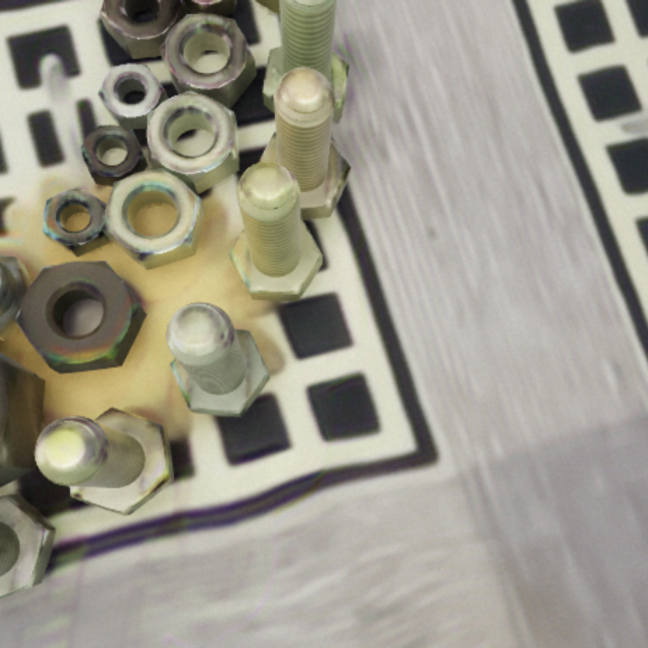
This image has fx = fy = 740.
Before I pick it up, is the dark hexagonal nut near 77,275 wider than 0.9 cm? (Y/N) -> Y
